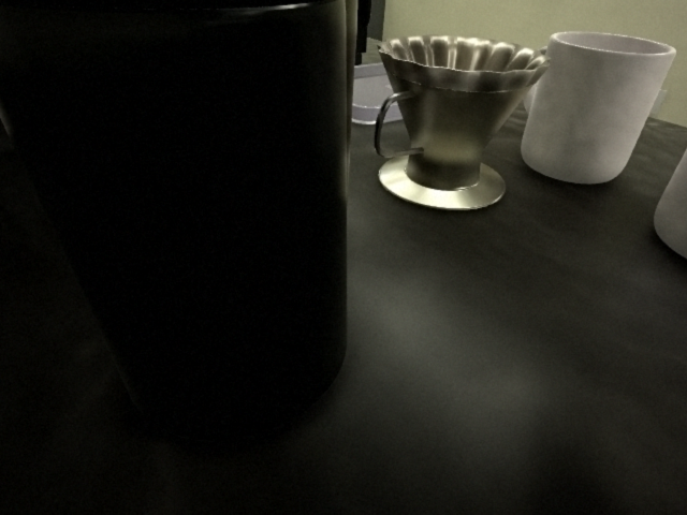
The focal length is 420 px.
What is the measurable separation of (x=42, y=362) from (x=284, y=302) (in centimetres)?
11.9

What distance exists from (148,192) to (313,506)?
102 millimetres

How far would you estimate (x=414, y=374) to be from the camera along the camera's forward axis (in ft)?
0.541

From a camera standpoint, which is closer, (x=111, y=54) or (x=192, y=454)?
(x=111, y=54)

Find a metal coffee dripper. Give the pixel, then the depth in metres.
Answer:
(443,93), 0.224 metres

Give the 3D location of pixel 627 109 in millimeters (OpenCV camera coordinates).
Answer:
(184, -96, 261)

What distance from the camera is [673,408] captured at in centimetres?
15.2

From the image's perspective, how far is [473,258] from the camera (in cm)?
22.7

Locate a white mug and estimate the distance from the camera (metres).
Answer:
(584, 104), 0.266 metres

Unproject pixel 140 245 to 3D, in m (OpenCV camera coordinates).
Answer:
(-0.044, -0.003, 0.095)

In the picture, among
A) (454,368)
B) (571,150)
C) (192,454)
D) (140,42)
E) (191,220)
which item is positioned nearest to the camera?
(140,42)

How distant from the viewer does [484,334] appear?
182 mm

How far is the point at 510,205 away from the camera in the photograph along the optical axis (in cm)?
27.3

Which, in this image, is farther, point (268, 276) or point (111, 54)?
point (268, 276)

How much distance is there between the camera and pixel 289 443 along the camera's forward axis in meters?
0.143

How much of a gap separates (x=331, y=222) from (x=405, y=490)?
8.7cm

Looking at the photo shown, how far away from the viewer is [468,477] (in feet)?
0.436

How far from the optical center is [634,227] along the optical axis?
0.829 ft
